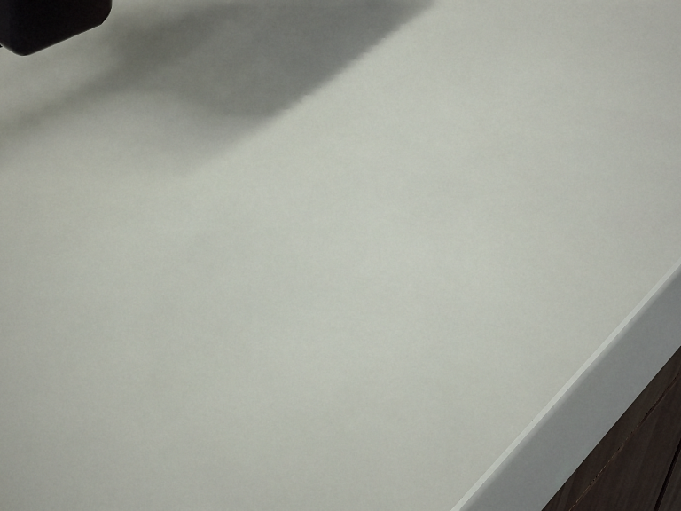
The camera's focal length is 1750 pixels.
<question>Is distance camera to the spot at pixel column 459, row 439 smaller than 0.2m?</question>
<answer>no</answer>
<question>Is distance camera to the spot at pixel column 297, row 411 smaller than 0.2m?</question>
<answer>no</answer>
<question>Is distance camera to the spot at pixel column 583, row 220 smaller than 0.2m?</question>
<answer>no</answer>
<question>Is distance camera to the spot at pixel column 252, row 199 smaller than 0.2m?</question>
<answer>no</answer>
